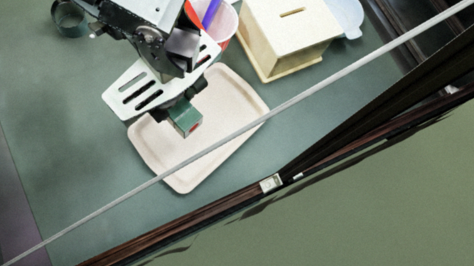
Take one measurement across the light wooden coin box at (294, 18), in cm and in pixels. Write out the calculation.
Physical span ≈ 18.4 cm
Opposite edges: (242, 47), (324, 2)
Apparent span = sqrt((324 - 242)^2 + (47 - 2)^2) = 94 px
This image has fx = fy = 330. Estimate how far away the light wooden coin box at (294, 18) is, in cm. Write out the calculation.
Depth = focal length * physical span / apparent span = 330 * 18.4 / 94 = 64.6 cm
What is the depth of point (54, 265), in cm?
46.1
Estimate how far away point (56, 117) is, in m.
0.542
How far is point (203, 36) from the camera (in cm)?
43.4
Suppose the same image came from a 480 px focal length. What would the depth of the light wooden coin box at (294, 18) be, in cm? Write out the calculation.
Depth = focal length * physical span / apparent span = 480 * 18.4 / 94 = 94.0 cm
